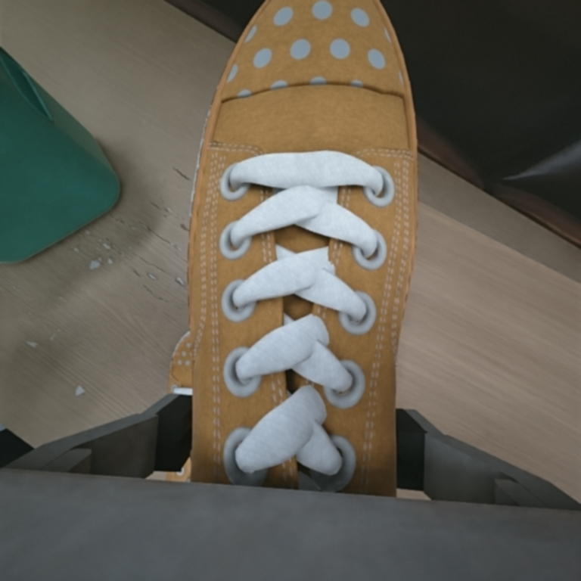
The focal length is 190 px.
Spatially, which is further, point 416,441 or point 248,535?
point 416,441

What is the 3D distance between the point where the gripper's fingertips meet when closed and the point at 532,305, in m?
0.179

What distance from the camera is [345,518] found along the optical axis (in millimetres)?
27

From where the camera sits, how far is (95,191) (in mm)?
265

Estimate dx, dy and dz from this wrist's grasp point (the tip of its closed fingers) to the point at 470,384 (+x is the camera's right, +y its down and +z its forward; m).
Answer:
(0.120, 0.010, 0.048)

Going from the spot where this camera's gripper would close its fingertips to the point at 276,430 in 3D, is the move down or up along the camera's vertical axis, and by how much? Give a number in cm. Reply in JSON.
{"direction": "up", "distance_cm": 2.4}

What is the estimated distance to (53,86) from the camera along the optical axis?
0.321m

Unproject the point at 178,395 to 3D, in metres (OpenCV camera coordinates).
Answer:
(-0.044, 0.042, 0.077)

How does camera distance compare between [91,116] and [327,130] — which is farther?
[91,116]

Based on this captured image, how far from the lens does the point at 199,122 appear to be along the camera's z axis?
1.035 feet

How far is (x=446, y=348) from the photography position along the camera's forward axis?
0.131m

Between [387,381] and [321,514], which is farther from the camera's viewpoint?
[387,381]

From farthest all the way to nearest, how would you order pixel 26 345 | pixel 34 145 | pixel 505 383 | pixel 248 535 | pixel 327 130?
pixel 26 345 → pixel 34 145 → pixel 505 383 → pixel 327 130 → pixel 248 535

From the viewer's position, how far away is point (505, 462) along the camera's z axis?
1.97 inches

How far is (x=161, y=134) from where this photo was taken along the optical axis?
0.315m

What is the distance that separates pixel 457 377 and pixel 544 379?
0.058 meters

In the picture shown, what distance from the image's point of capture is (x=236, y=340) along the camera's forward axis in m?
0.051

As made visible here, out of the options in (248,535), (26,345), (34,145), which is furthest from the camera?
(26,345)

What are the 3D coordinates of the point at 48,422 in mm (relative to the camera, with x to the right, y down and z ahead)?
(-359, 196, 287)

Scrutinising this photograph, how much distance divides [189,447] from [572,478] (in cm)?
23.5

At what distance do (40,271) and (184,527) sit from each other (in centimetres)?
47.0

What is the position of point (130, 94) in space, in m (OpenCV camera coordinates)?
(-0.264, -0.322, 0.319)

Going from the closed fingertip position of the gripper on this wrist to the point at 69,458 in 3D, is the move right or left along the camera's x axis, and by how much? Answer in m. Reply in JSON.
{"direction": "left", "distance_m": 0.049}

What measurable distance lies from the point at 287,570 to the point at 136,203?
41.3 cm

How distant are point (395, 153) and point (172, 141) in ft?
1.295

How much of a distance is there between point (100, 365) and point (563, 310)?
20.03 inches

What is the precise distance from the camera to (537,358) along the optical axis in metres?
0.130
